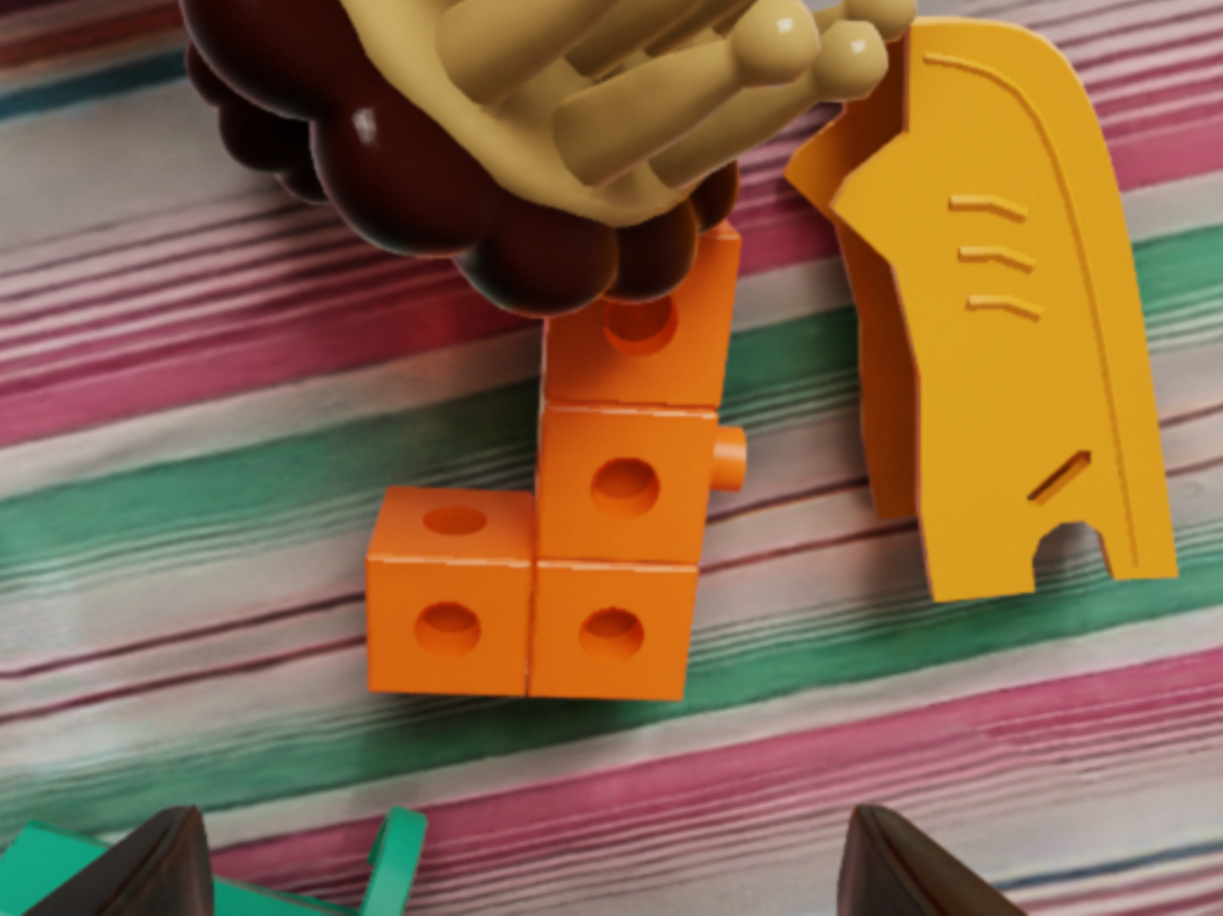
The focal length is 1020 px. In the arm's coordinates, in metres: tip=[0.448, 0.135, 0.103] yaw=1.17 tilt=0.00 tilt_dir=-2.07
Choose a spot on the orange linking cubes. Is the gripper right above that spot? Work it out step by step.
Orange linking cubes: at (619, 468)
Going straight down, the gripper lands at: (525, 650)
Error right in the image ~ 0.011 m
Error up in the image ~ 0.023 m
Image right, in the arm's axes = (cos(yaw), sin(yaw)) = (cos(1.17), sin(1.17)) = (0.390, 0.921)
Image up, in the arm's axes = (-sin(yaw), cos(yaw)) = (-0.921, 0.390)
Move = error right * image right + error up * image up = 0.011 * (0.390, 0.921) + 0.023 * (-0.921, 0.390) = (-0.017, 0.019) m
New position = tip + move = (0.448, 0.135) + (-0.017, 0.019) = (0.431, 0.154) m
Distance to move = sqrt((-0.017)**2 + 0.019**2) = 0.025 m
Lined up (within 0.02 m)? 0.025 >= 0.02, so no
